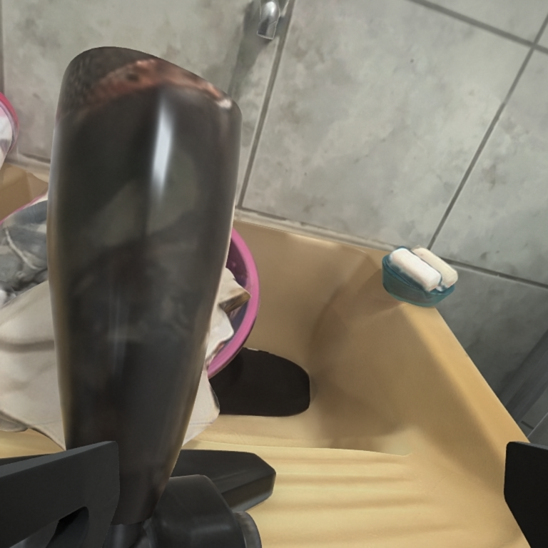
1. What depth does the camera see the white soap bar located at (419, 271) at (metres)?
0.478 metres
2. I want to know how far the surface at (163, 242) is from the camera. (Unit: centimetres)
16.6 centimetres
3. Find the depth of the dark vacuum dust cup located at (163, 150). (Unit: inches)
6.8 inches
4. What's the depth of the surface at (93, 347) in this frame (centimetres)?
15.3 centimetres
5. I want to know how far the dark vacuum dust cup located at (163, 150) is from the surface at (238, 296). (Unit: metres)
0.205 metres
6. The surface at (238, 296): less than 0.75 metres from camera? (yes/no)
Yes
